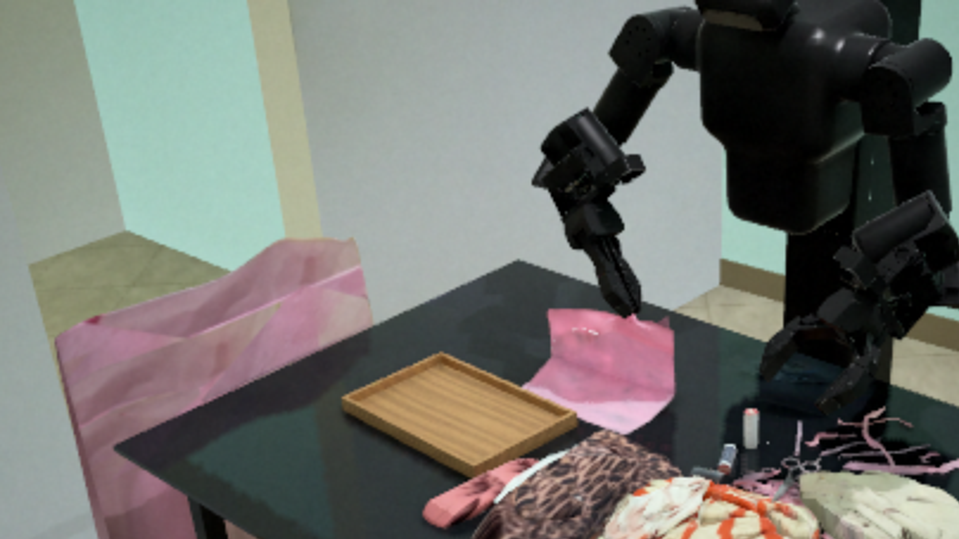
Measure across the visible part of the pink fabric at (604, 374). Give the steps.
Actual size ≈ 17.6 cm
Opposite edges: (588, 422), (623, 318)
Size in pixels = √((623 − 588)² + (422 − 318)²) = 110 px
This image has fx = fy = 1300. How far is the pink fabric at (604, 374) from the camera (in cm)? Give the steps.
Depth = focal length × actual size / size in pixels = 1300 × 17.6 / 110 = 208.0 cm
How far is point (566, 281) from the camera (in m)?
2.595
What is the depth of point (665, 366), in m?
2.086
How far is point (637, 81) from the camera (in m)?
2.241
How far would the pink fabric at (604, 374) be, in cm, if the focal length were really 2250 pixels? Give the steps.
Depth = focal length × actual size / size in pixels = 2250 × 17.6 / 110 = 360.0 cm
